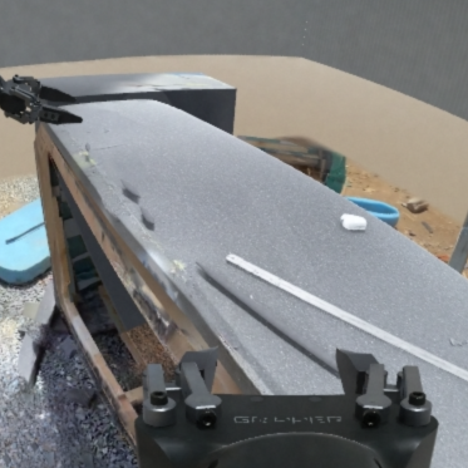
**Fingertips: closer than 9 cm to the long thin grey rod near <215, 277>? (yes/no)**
no

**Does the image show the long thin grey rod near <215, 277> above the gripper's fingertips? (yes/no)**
Yes.

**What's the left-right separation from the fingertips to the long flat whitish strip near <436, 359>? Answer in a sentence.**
The sideways correction needed to align the end effector with the long flat whitish strip near <436, 359> is 16 cm right.

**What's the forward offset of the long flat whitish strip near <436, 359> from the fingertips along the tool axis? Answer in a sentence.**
The approach depth from the fingertips to the long flat whitish strip near <436, 359> is about 14 cm.

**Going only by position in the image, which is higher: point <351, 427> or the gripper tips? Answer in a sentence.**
In the image, the gripper tips appear higher than point <351, 427>.

